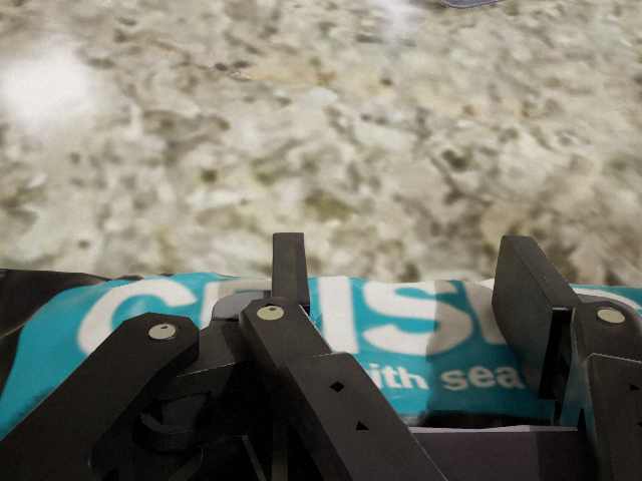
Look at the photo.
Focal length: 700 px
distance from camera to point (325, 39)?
It's 288 mm away.
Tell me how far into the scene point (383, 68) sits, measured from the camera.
It's 280 mm away.
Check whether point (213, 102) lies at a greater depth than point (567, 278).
Yes.
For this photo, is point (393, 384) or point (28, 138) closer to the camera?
It looks like point (393, 384) is nearer.
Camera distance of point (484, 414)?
It's about 145 mm away.
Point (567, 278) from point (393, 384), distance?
It comes to 100 mm.
